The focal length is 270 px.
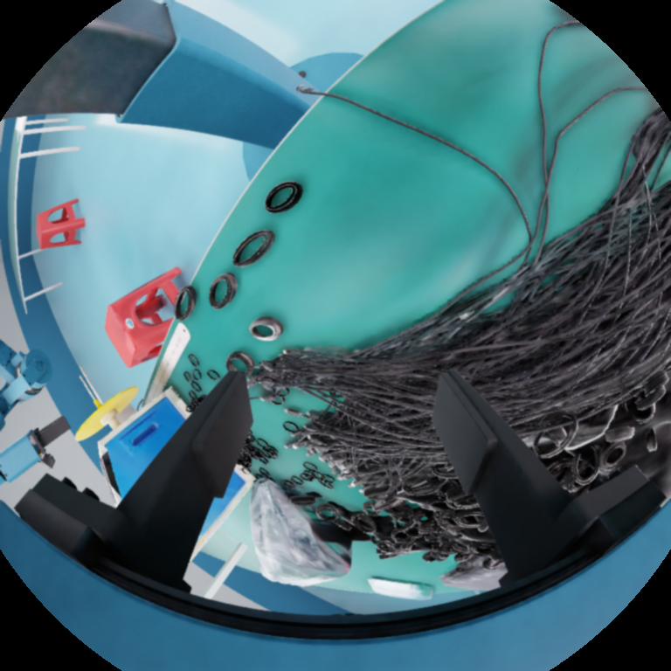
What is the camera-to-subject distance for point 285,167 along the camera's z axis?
0.270m

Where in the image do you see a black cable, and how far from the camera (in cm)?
(310, 93), 21.2 cm

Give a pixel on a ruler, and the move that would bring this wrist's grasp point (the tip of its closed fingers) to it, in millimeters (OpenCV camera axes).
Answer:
(166, 370), offset (-387, 56, 437)

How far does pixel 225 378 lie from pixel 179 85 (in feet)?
1.167

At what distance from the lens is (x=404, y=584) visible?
0.607 meters

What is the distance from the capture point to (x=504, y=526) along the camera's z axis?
0.047 meters

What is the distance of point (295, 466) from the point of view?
496mm

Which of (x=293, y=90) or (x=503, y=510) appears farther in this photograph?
(x=293, y=90)

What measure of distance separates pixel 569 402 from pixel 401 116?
1.063ft

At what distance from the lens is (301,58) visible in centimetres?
72.0

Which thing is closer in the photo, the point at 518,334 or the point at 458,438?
the point at 458,438

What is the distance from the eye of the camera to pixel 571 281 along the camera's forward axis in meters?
0.198

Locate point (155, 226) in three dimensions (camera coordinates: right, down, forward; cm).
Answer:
(-113.2, -68.2, 136.7)

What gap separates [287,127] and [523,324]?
0.514 metres

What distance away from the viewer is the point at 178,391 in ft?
1.823

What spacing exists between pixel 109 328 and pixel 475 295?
1612mm

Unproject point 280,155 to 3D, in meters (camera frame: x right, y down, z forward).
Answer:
(-0.064, -0.208, 0.266)

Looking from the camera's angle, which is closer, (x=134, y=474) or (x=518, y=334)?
(x=518, y=334)

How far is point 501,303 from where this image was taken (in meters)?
0.248
